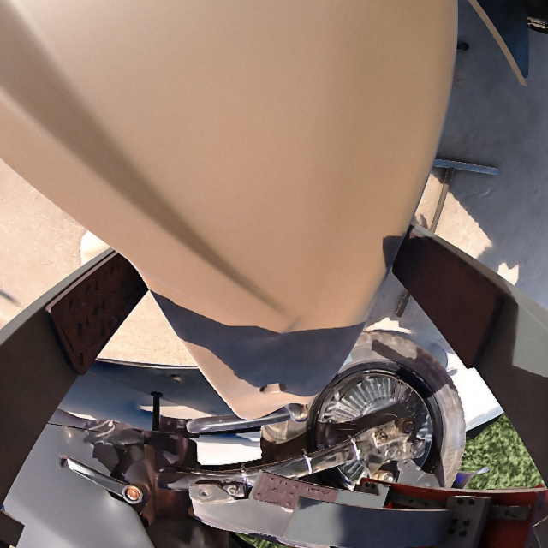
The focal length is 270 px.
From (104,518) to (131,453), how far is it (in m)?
0.11

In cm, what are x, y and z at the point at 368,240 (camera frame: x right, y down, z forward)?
(2.5, -0.9, 7.0)

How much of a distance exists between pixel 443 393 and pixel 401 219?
1.722ft

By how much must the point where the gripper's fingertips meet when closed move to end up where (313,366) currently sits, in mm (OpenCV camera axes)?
(19, 51, 25)

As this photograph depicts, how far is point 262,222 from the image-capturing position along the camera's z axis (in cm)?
6.0

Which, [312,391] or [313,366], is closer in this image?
[313,366]

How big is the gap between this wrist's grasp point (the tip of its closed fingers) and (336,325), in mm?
36

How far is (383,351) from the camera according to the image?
0.47 metres

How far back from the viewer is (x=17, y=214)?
252mm

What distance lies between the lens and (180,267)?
0.06 m

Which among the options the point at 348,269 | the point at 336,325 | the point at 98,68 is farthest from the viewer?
the point at 336,325

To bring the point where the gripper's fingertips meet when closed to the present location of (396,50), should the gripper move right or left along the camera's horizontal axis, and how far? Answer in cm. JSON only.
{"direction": "right", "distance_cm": 2.3}

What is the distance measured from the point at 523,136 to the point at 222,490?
2.154 ft

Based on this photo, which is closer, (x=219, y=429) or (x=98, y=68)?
(x=98, y=68)

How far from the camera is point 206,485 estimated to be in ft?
0.88

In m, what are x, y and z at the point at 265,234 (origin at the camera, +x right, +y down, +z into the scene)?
(-0.002, -0.009, 0.063)

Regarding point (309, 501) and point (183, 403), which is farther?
point (183, 403)

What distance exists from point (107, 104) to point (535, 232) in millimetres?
687

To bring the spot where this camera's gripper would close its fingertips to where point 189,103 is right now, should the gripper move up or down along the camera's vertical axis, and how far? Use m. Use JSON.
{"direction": "up", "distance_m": 0.022}

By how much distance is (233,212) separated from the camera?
0.06 meters

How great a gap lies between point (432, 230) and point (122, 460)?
0.54 m

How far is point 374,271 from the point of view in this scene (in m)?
0.08

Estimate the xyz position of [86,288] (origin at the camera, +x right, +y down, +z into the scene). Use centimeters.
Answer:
(-4.6, 0.4, 5.6)

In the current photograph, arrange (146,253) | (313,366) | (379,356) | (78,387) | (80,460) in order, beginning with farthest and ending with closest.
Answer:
(78,387), (379,356), (80,460), (313,366), (146,253)

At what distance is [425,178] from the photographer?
58mm

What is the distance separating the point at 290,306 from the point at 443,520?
143 millimetres

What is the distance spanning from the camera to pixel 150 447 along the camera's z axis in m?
0.31
